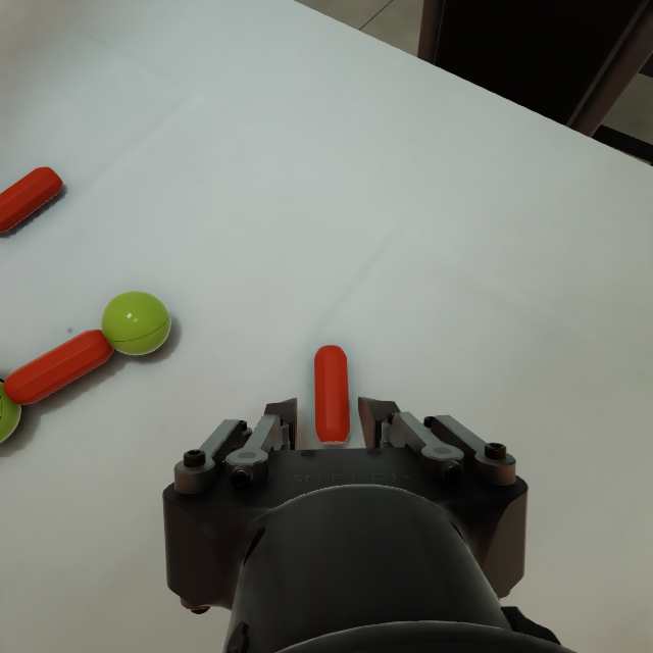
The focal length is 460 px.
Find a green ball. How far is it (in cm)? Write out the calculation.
Pixel: (139, 334)
Edge pixels: (136, 291), (136, 354)
Size in pixels = 354 - 291 = 63 px
Real size ~ 3.3 cm
Distance from the camera = focal length * real size / size in pixels = 460 * 3.3 / 63 = 24.1 cm
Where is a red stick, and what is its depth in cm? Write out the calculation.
Pixel: (330, 411)
Edge pixels: (329, 345), (333, 444)
Size in pixels = sqrt((333 - 329)**2 + (444 - 345)**2) = 99 px
Real size ~ 5.1 cm
Distance from the camera = focal length * real size / size in pixels = 460 * 5.1 / 99 = 23.7 cm
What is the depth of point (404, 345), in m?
0.26
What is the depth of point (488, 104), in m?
0.34
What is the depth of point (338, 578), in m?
0.06
